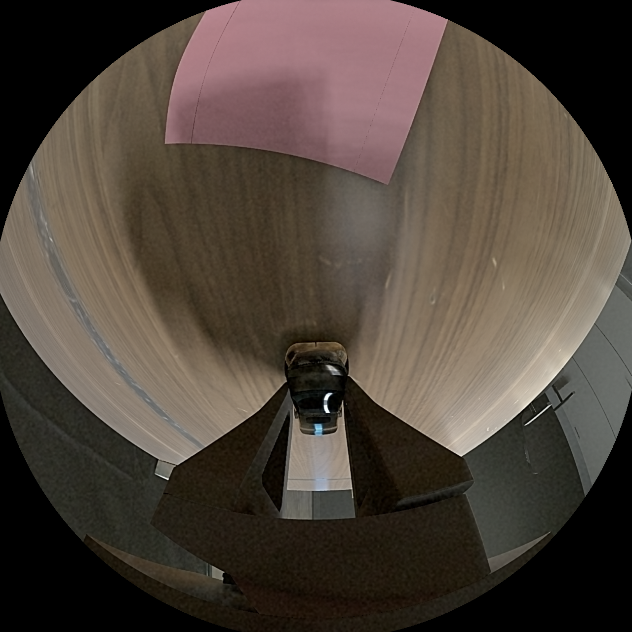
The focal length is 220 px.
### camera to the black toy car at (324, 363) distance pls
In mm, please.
roughly 92 millimetres

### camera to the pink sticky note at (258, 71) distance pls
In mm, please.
roughly 35 millimetres

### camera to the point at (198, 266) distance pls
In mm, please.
roughly 79 millimetres

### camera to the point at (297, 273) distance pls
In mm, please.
roughly 82 millimetres

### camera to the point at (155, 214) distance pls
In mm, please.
roughly 63 millimetres

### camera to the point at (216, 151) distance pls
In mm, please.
roughly 53 millimetres

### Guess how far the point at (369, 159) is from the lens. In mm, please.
roughly 54 millimetres

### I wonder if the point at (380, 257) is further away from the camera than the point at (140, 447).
no

